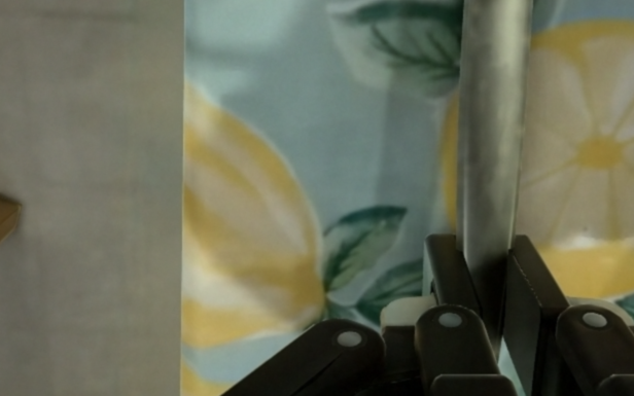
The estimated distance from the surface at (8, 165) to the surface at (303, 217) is 88.5cm.
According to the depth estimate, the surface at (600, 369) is 10.9cm from the camera.
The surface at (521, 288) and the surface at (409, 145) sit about 4.8cm from each other.
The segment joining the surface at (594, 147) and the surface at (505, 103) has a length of 3.9cm.
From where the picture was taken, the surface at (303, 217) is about 18.2cm away.
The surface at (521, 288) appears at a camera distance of 14.4cm.
